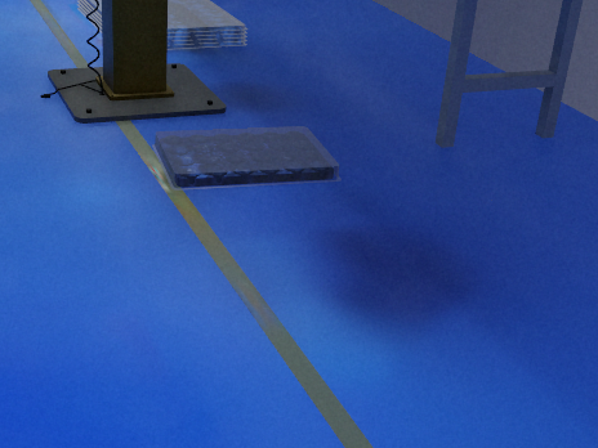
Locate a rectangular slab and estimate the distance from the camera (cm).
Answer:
[210,27], 340.4 cm

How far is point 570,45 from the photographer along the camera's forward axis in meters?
2.74

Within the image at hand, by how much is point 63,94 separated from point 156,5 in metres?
0.38

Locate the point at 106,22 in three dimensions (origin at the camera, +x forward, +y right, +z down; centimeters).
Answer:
(279.5, -55.6, -58.3)

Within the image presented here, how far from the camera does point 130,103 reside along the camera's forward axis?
9.134 ft

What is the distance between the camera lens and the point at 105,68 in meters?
2.88

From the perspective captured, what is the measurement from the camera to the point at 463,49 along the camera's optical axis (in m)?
2.60

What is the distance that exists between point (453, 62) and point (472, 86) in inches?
3.80

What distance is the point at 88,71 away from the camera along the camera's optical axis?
301.7 cm

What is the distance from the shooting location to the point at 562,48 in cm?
273.3

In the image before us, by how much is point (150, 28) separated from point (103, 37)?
0.568 feet

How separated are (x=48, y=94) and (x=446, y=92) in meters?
1.14

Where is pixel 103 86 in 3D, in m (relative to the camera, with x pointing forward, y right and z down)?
(2.860, -0.579, -0.408)

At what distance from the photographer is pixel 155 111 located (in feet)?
9.00

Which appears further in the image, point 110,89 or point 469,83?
point 110,89

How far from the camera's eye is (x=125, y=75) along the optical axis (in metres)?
2.79
